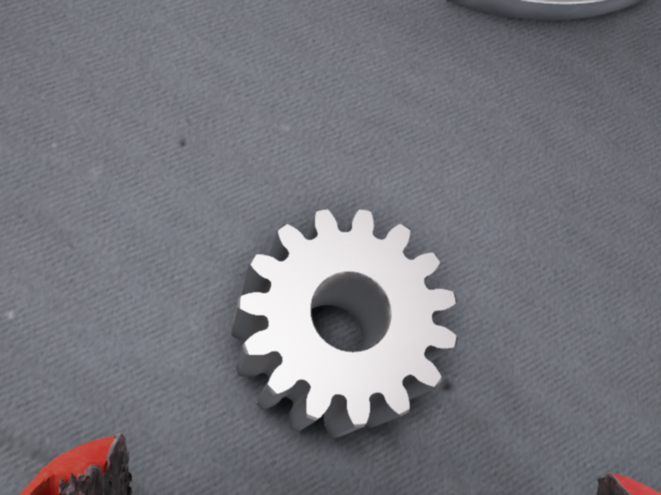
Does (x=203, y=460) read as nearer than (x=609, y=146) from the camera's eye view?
Yes

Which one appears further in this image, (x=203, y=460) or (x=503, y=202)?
(x=503, y=202)

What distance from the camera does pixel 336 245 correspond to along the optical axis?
14.2 cm

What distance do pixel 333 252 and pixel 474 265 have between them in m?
0.047

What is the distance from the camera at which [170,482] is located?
148 mm

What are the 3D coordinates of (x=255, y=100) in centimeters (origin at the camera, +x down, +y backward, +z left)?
(-3.5, -17.8, 1.8)

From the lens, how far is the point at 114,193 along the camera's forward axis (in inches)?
6.49

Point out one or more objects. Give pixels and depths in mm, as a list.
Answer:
- gear (371, 268): 142 mm

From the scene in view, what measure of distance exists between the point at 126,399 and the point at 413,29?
0.116m

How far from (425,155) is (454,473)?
2.95 inches

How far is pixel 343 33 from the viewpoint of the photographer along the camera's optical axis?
0.189 meters

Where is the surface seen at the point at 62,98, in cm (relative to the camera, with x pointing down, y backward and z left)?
(-3.4, -17.0, 6.2)

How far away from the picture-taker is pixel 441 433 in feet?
0.526

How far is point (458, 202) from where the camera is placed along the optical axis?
17.9 centimetres

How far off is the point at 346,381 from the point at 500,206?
0.070 meters

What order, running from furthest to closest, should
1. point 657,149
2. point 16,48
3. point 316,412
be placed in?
point 657,149 → point 16,48 → point 316,412

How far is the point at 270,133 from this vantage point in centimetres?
17.6

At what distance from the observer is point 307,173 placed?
175 mm
